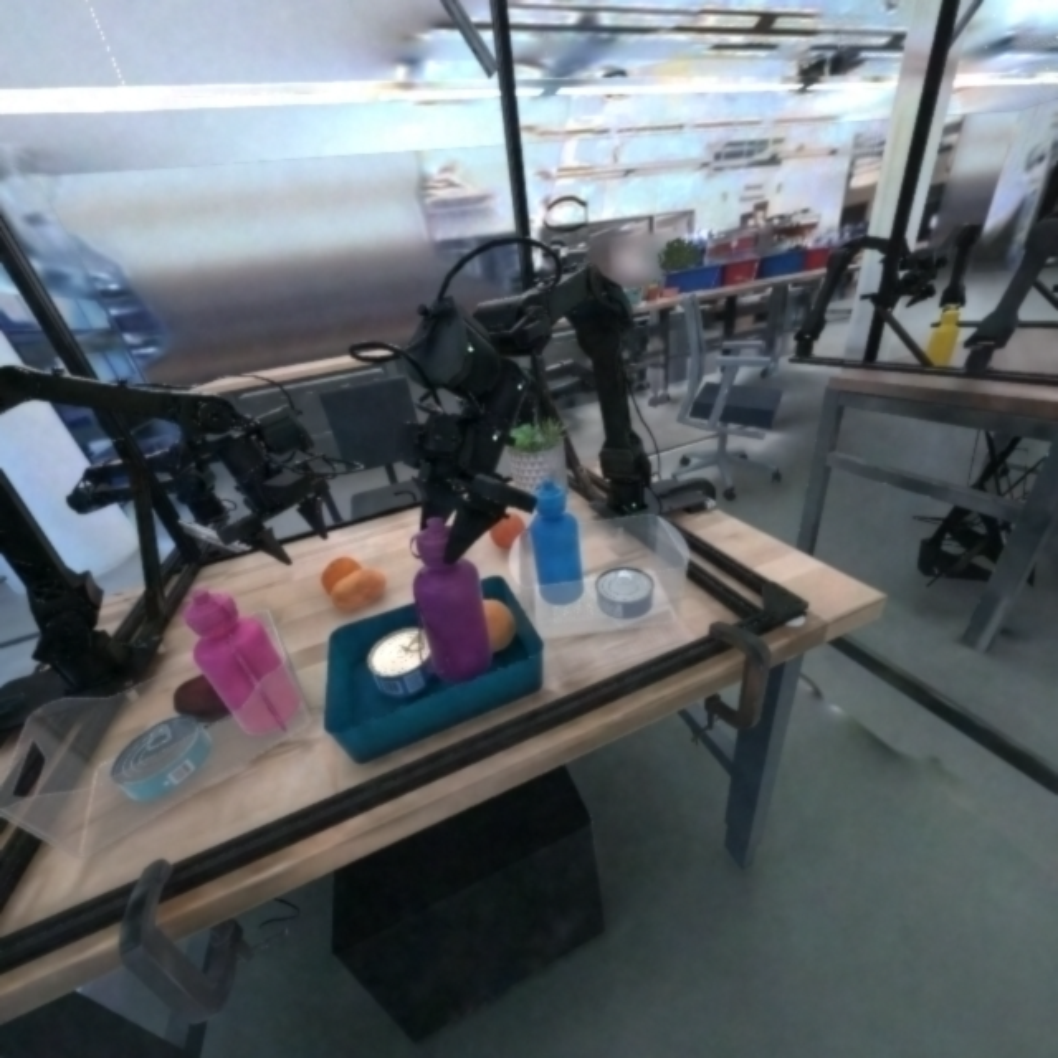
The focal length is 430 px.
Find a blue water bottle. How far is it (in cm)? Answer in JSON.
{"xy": [562, 539], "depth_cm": 60.6}
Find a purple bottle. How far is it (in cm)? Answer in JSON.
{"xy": [445, 609], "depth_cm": 45.0}
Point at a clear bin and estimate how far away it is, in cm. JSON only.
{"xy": [61, 731], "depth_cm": 49.6}
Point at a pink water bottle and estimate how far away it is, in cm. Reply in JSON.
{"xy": [233, 673], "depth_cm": 48.2}
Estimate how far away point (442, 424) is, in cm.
37.6
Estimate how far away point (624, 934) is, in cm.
95.6
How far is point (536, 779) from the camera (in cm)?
82.0
